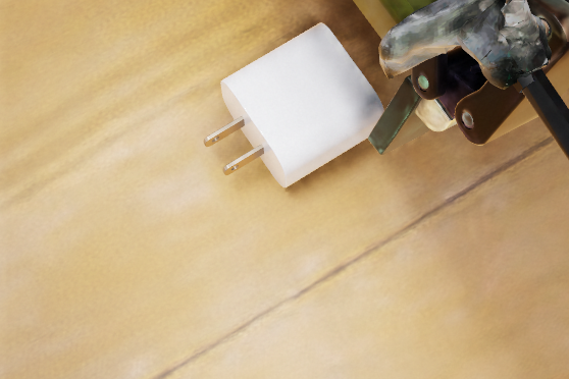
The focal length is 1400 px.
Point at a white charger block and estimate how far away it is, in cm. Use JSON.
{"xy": [309, 128], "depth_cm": 47.8}
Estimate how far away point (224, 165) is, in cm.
50.3
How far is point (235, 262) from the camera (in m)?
0.491
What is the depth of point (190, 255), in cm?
49.1
